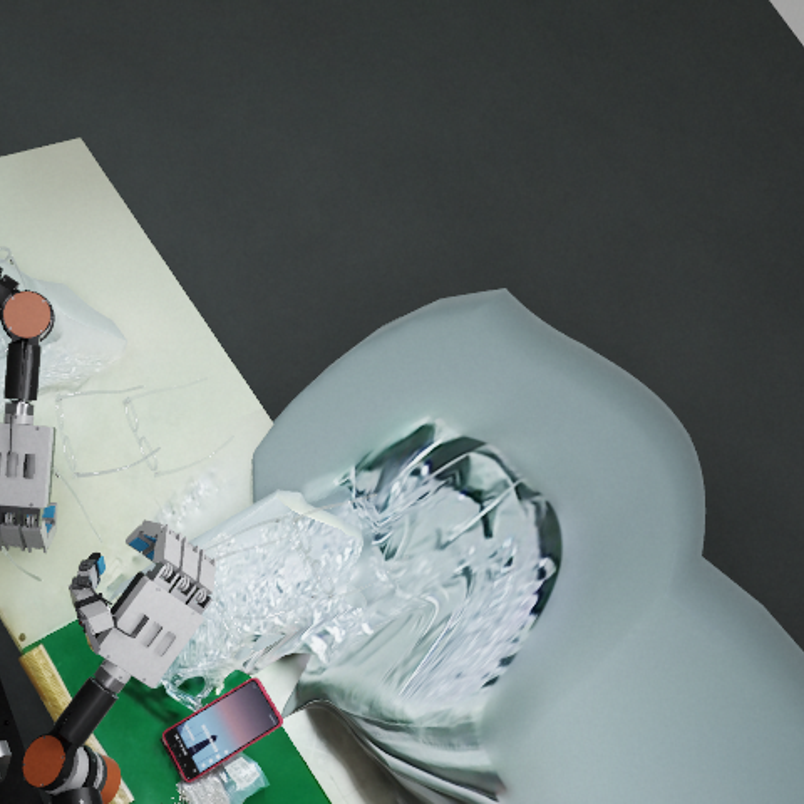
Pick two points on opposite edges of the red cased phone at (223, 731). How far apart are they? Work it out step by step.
Real size: about 7.8 cm
Endpoints: (207, 705), (237, 753)
Size in the image = sqrt((237 - 207)^2 + (753 - 705)^2) = 57 px
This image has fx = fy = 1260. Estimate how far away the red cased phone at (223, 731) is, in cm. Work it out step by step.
Distance from the camera = focal length * real size / size in the image = 1260 * 7.8 / 57 = 172.4 cm
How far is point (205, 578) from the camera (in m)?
1.65
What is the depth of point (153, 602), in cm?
160.0
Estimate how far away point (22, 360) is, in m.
1.73
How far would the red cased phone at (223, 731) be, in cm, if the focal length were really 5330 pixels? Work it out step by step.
Distance from the camera = focal length * real size / size in the image = 5330 * 7.8 / 57 = 729.4 cm
